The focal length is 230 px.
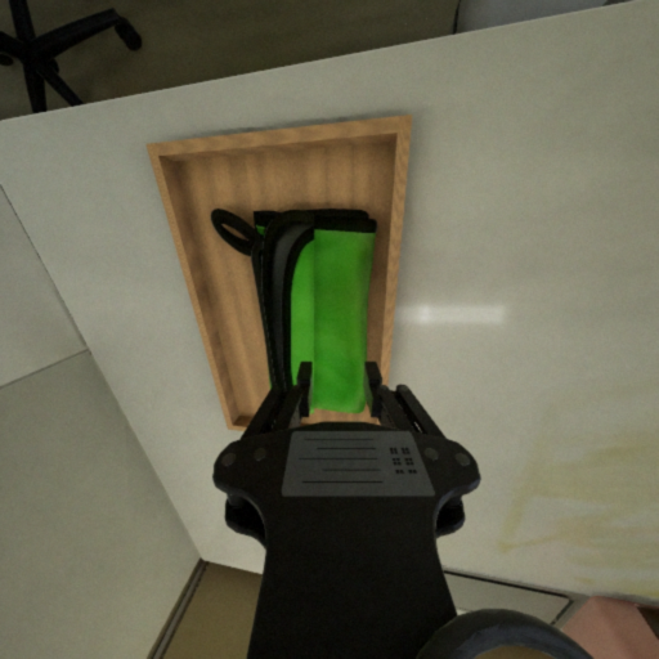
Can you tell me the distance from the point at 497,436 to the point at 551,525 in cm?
16.9

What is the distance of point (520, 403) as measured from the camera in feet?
0.770

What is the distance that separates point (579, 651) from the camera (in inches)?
1.41

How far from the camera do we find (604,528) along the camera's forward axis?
0.283 metres

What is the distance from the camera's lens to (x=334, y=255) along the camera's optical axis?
189 millimetres

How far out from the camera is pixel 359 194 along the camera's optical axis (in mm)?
178

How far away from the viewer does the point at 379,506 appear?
6.7cm

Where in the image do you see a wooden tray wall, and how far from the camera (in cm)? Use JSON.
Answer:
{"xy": [198, 147], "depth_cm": 16.9}

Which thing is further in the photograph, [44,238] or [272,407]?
[44,238]

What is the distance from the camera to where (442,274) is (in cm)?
19.8

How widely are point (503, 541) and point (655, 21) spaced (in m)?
0.508

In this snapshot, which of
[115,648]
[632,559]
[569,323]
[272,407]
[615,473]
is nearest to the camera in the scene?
[272,407]

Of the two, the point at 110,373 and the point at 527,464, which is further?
the point at 110,373

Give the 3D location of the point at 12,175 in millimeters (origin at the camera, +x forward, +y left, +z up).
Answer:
(231, 314, 152)

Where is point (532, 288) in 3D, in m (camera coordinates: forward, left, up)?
(0.190, -0.165, 0.033)

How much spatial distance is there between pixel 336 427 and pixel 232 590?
725 mm

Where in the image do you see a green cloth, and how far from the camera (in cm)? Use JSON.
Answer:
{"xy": [318, 306], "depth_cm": 21.2}

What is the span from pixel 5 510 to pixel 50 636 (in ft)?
0.620

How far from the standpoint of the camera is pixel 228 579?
53.7cm
